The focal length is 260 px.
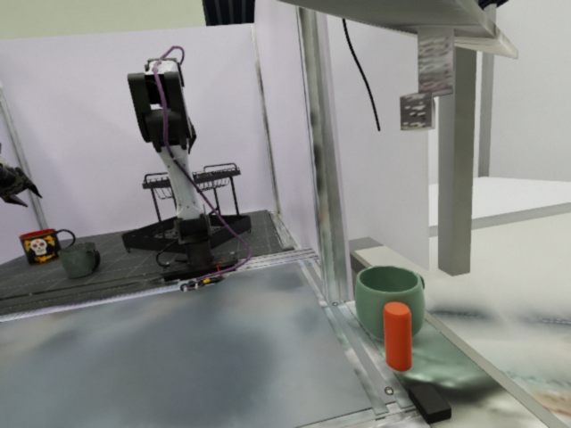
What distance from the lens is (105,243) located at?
1.151 metres

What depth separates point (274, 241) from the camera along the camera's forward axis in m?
0.889

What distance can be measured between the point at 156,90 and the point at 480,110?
72.10 inches

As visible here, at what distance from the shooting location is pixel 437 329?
378 mm

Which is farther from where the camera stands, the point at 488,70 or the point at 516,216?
the point at 488,70

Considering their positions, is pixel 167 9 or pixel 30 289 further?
pixel 167 9

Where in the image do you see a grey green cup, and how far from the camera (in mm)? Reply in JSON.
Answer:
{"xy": [82, 259], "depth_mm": 762}

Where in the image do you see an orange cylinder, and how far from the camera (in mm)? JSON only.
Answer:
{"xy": [395, 349], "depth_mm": 311}

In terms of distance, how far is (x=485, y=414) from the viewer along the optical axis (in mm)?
258

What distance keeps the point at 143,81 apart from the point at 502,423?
2.274ft

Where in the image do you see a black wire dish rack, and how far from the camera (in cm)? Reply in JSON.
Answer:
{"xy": [136, 237], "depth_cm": 90.9}

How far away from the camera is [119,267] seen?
0.819 m

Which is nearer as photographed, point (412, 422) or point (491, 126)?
point (412, 422)

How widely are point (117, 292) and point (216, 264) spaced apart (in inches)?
9.60

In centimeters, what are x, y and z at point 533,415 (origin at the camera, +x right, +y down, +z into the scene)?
(24.1, 19.5, 25.1)

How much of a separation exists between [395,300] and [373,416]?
0.130m

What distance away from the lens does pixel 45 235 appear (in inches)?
38.04

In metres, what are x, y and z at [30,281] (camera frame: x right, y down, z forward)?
(-0.789, 0.209, 0.802)

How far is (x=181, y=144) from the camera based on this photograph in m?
0.537

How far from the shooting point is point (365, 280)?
1.367 ft
